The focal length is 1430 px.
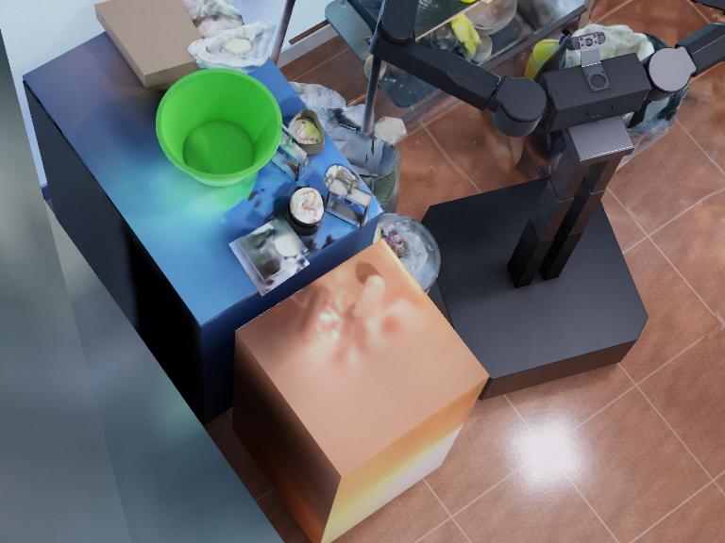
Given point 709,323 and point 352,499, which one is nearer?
point 352,499

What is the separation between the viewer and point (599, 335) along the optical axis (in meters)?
4.425

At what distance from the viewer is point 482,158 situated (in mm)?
4918

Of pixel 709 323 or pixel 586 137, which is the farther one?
pixel 709 323

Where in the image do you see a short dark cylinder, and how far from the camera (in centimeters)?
(301, 220), 369.7 centimeters

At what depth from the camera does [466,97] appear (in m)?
3.614

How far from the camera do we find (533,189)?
4.603 metres

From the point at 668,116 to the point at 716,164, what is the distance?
0.581m

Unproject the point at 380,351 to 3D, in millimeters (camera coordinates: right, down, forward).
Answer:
(47, 205, 3676)

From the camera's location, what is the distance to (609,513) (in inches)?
175.96

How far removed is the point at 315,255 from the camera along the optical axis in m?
3.745

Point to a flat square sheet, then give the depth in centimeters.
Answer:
(266, 285), 368.6 centimeters

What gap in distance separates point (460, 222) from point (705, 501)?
117.4 centimetres

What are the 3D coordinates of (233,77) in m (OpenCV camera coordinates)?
(-0.337, -0.507, 3.739)

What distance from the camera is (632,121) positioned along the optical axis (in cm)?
492.3

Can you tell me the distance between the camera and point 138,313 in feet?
14.252

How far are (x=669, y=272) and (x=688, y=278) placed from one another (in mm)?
66

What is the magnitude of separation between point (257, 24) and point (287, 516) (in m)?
1.499

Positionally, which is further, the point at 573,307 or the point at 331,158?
the point at 573,307

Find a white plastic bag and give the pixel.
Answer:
[259, 41]

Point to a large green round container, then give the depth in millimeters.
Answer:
(227, 105), 3814 millimeters
